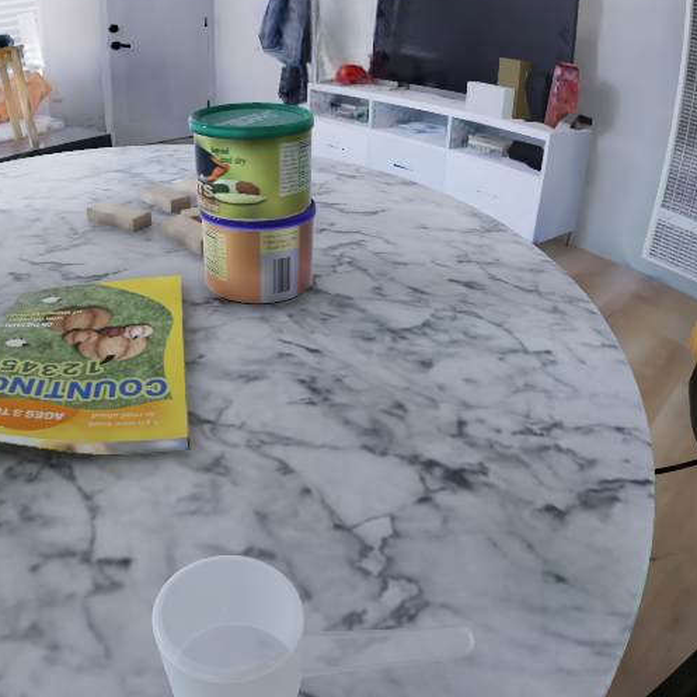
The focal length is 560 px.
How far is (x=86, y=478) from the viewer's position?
0.244m

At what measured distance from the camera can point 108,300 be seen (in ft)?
1.228

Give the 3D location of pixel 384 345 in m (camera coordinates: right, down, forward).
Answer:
(0.024, -0.002, 0.367)

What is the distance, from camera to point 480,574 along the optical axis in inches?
8.68

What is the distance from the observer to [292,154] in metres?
0.353

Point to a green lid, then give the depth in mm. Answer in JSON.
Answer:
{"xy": [237, 115], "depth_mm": 369}

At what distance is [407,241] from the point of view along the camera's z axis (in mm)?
528

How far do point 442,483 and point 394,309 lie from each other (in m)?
0.174

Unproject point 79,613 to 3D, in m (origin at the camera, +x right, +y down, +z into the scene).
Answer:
(-0.102, 0.105, 0.183)

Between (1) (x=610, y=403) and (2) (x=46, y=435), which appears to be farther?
(1) (x=610, y=403)

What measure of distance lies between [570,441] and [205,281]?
0.959ft

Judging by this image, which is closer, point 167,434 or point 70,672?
point 70,672

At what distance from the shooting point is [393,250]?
0.507 meters

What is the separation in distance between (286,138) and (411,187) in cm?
37.7

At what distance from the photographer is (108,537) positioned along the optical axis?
0.712 ft

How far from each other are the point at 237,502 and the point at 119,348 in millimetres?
139

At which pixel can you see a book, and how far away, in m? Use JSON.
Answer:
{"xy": [32, 376], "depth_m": 0.282}

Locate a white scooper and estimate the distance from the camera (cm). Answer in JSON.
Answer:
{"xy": [233, 612], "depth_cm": 14.7}

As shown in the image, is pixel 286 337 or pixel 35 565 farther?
pixel 286 337

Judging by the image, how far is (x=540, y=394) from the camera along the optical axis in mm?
333
